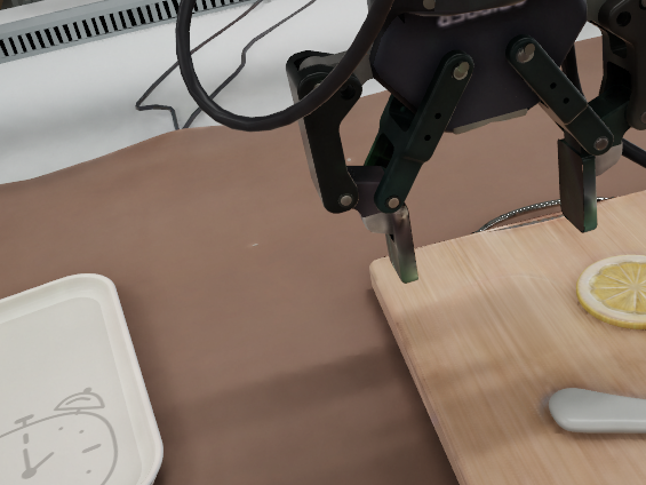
The spot at pixel (26, 469) lies at a distance from the grey knife @ (579, 403) of about 0.284 m.
Between the spot at pixel (166, 206) and the spot at pixel (617, 53), the distance is 0.410 m.
Measured from the camera, the grey knife @ (579, 403) is 0.373 m away.
The distance between the camera and the spot at pixel (26, 469) comes out to 0.427 m.
As for the spot at pixel (258, 279) and the spot at pixel (534, 407), the farther away is the spot at pixel (258, 279).
In camera coordinates, the spot at pixel (245, 18) has a depth of 1.063 m.
The segment joining the spot at pixel (245, 18) and the spot at pixel (534, 407) has a length of 0.801 m.
